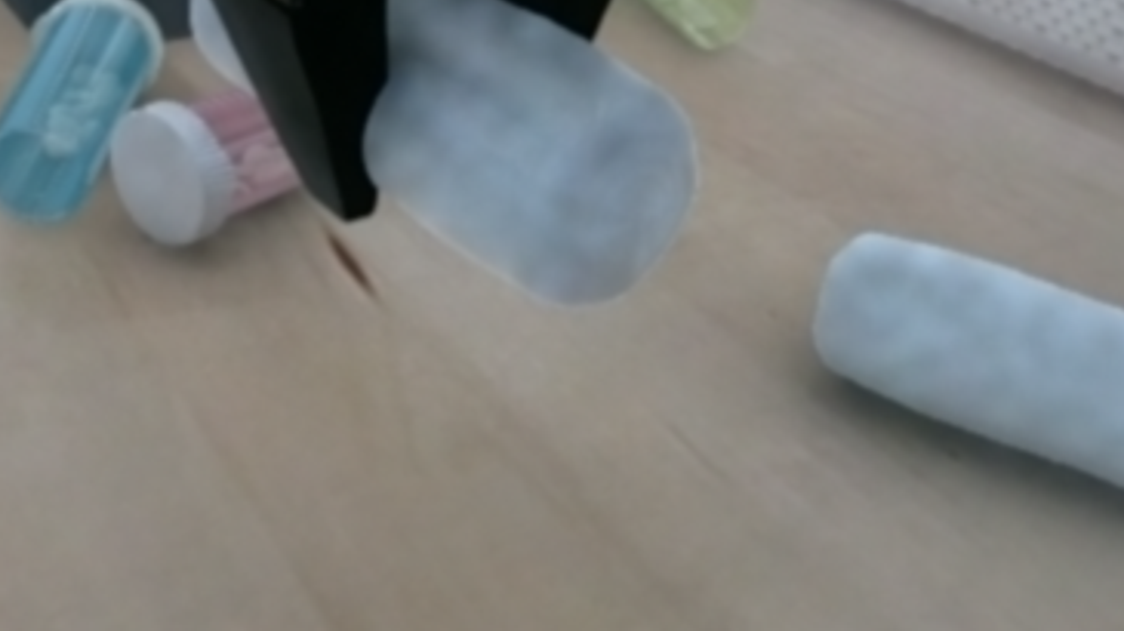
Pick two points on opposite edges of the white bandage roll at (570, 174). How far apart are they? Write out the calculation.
Actual span ≈ 3.7 cm
Edge pixels: (388, 70), (677, 235)
Span in the image = √((677 - 388)² + (235 - 70)²) = 333 px
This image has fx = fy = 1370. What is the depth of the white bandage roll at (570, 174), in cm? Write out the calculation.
Depth = focal length × actual span / span in the image = 1370 × 3.7 / 333 = 15.2 cm
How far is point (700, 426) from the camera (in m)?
0.228
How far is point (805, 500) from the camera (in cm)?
21.3
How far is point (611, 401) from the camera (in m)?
0.233
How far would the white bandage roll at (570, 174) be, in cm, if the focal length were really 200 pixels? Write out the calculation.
Depth = focal length × actual span / span in the image = 200 × 3.7 / 333 = 2.2 cm
